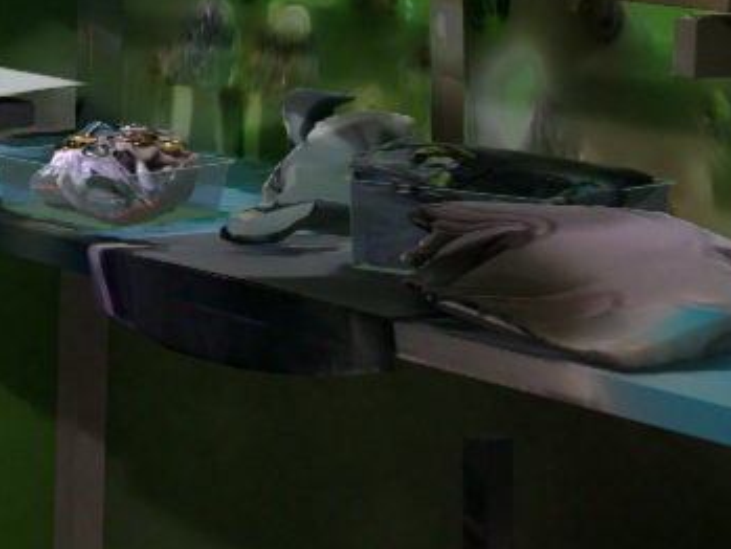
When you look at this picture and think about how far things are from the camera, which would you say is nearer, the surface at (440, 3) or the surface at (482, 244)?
surface at (482, 244)
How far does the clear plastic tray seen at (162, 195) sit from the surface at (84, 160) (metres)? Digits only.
0.07
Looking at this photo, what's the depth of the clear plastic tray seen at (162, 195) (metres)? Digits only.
2.93
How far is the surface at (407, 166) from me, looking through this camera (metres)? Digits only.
2.74
